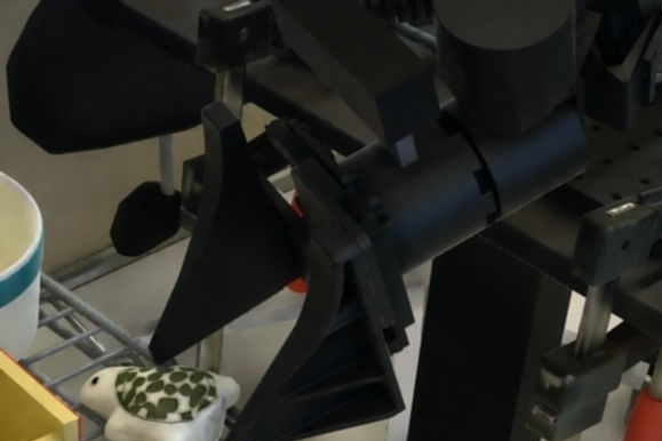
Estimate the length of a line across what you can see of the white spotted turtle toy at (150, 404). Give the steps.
Actual span ≈ 6.5 cm
Opposite edges: (82, 386), (224, 425)
Span in pixels = sqrt((224 - 82)^2 + (425 - 386)^2) = 147 px
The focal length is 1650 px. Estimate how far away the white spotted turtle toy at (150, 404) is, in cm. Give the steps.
Distance = focal length * actual span / span in pixels = 1650 * 6.5 / 147 = 73.0 cm
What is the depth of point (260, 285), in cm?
77.1
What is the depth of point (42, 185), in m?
1.976
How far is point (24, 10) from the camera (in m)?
1.821
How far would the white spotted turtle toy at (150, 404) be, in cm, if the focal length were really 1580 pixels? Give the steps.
Distance = focal length * actual span / span in pixels = 1580 * 6.5 / 147 = 69.9 cm
